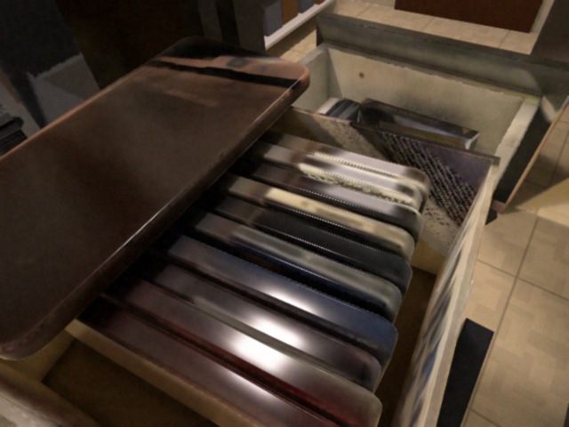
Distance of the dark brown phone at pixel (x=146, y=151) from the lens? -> 13.0 cm
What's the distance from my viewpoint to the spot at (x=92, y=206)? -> 11.4 cm
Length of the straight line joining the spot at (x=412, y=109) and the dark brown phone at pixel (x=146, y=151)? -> 42.7 cm
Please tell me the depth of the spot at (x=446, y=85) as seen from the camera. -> 43.1 cm
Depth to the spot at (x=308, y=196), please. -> 13.2 cm
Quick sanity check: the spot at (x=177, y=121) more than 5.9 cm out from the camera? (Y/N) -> Y
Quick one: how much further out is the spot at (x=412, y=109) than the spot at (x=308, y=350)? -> 38.3 cm
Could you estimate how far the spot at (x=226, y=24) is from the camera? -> 69.4 cm
